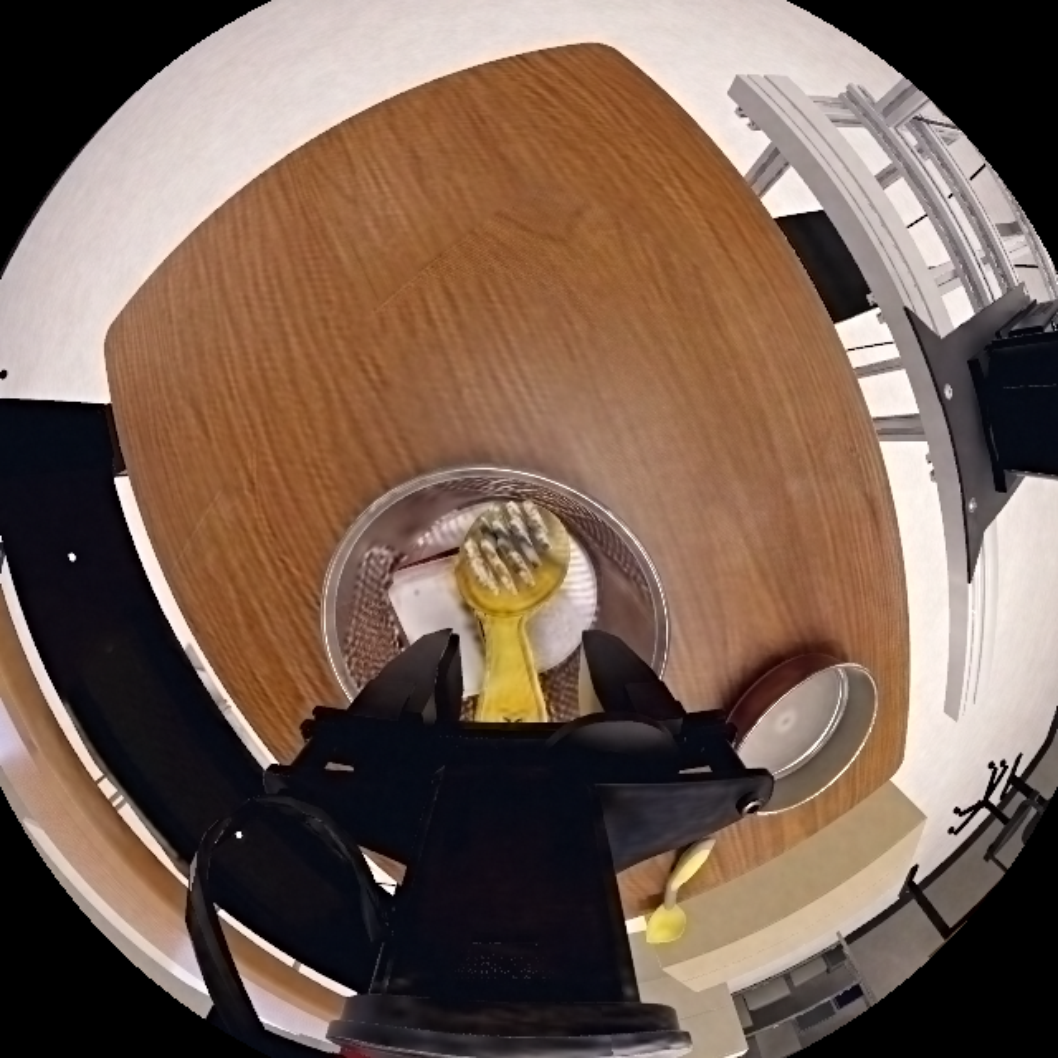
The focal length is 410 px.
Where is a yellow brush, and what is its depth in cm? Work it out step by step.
Position in the image: (526, 567)
Edges: (512, 502), (512, 720)
Size in pixels = 720 − 502 = 218 px
Actual size ≈ 8.4 cm
Distance from the camera = focal length × actual size / size in pixels = 410 × 8.4 / 218 = 15.8 cm
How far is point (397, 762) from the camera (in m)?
0.069
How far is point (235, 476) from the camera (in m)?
0.166
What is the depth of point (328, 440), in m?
0.163
